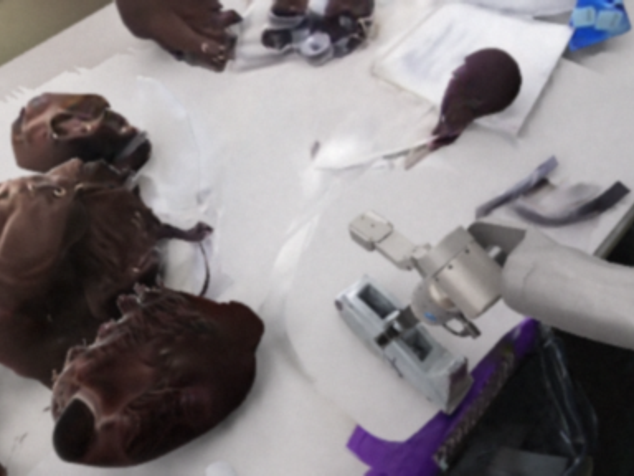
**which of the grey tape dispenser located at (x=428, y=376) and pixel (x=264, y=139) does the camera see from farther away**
Pixel (x=264, y=139).

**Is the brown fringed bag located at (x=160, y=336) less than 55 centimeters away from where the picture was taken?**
No.

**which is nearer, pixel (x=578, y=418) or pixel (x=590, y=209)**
Pixel (x=578, y=418).

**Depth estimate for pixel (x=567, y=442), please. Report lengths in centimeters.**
Roughly 81.0 centimeters.

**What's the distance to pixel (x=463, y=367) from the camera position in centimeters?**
Roughly 68.7 centimeters.

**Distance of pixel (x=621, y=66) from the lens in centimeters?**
Roughly 112.0 centimeters.

